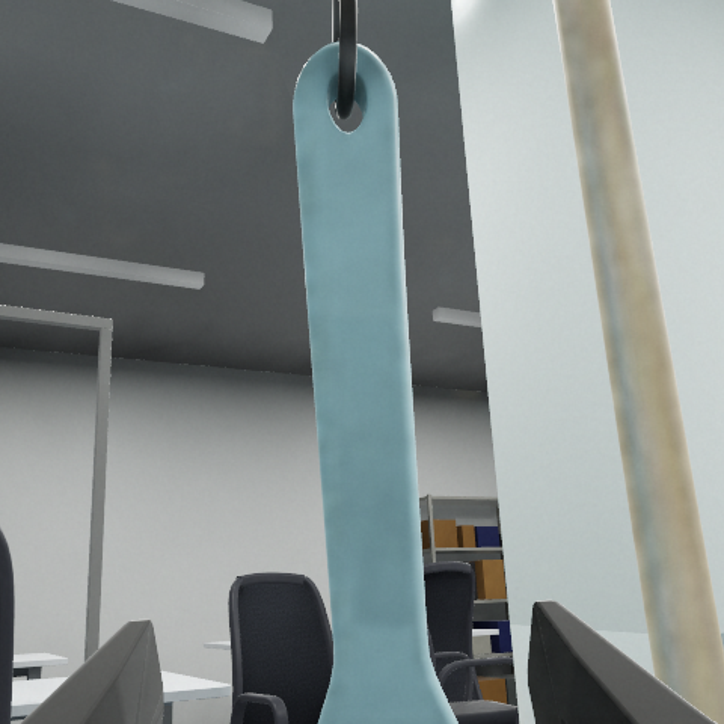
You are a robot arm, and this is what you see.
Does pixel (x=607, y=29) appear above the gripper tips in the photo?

Yes.

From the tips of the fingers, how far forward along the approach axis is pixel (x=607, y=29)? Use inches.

Close to 6.1 inches.

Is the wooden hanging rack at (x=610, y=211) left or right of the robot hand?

I'm going with right.

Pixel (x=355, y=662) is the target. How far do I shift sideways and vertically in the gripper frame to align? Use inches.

It's 0.1 inches right and 1.1 inches down.

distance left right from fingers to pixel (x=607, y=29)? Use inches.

Best guess: 3.1 inches right.

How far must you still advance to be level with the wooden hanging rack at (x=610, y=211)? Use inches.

That'd be 4.7 inches.

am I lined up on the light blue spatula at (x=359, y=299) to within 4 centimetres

Yes.

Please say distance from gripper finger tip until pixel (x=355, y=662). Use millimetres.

About 38 millimetres.

